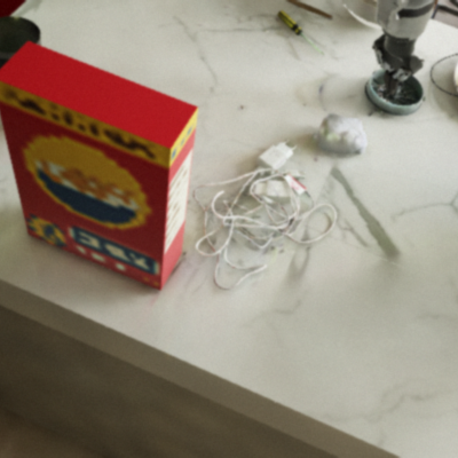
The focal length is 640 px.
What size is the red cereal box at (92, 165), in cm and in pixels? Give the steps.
True size ~ 23.6 cm
Edges: (3, 130), (187, 202)
Size in the image = sqrt((187 - 3)**2 + (202 - 130)**2) = 198 px
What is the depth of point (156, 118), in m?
0.699
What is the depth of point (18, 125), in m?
0.746
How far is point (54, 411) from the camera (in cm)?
152.6
